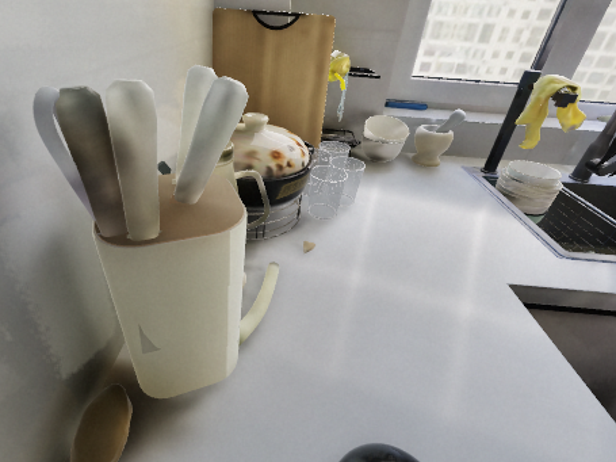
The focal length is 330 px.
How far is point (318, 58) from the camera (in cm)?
76.2
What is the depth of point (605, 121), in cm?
108.7
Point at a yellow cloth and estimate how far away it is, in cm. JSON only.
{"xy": [540, 106], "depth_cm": 77.2}
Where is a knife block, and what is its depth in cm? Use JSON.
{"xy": [202, 312], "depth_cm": 31.0}
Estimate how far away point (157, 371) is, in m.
0.337
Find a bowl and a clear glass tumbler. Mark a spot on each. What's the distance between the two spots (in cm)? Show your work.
Bowl: pixel (542, 172), depth ≈ 87.8 cm
Clear glass tumbler: pixel (322, 184), depth ≈ 66.0 cm
Difference across the image ≈ 62.9 cm
Depth difference = 87.8 - 66.0 = 21.8 cm
Total distance = sqrt(difference across the image^2 + depth difference^2) = sqrt(62.9^2 + 21.8^2) = 66.6 cm
